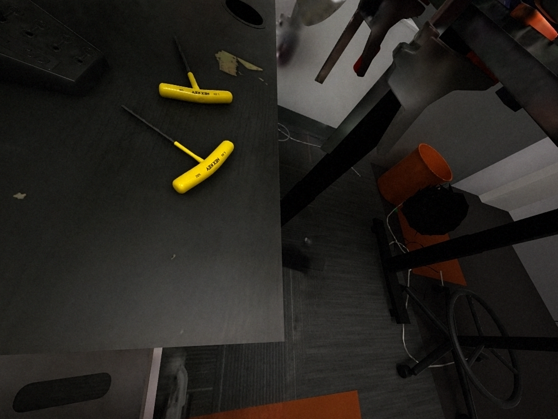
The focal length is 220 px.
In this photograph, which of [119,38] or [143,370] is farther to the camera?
[143,370]

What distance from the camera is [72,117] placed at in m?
0.18

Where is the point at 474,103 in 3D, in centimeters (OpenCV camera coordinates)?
(121.1, -65.2, 133.9)

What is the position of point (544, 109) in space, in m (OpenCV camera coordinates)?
(0.165, -0.062, 0.135)

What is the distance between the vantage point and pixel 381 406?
93.8cm

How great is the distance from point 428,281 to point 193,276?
1706 millimetres

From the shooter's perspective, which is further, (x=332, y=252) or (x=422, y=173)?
(x=422, y=173)

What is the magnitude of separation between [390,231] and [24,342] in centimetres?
166.1

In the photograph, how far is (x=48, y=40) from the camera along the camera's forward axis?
184 millimetres

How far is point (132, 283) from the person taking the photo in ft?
0.49

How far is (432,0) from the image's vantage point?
23.9 centimetres

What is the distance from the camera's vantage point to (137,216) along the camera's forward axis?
16.9 cm

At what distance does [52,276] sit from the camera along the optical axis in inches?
5.26

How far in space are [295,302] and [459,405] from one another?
1.04m

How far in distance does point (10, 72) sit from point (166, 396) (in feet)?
2.81

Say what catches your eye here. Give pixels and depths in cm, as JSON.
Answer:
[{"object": "high stool", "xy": [529, 343], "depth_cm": 88.8}]

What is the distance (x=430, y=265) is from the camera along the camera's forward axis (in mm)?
1525

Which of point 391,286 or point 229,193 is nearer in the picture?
point 229,193
